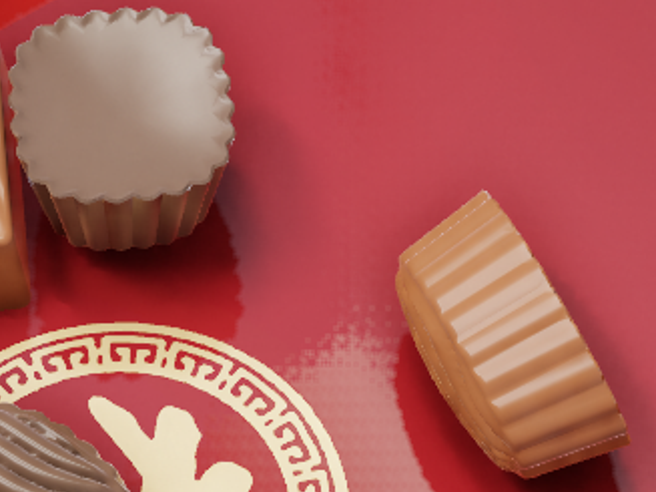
In this picture, how far from the camera is the brown oblong chocolate at [462, 294] (m)? Round it. Answer: 0.42 m from the camera.
Looking at this photo, what's the depth of pixel [279, 5] (m)? Round it. Answer: 0.47 m or so.
Distance between pixel [319, 3] and the brown oblong chocolate at [462, 294] please
Answer in m. Round it. Answer: 0.06 m
does pixel [195, 346] sit further than 1 m away from the lens
True or false? Answer: false
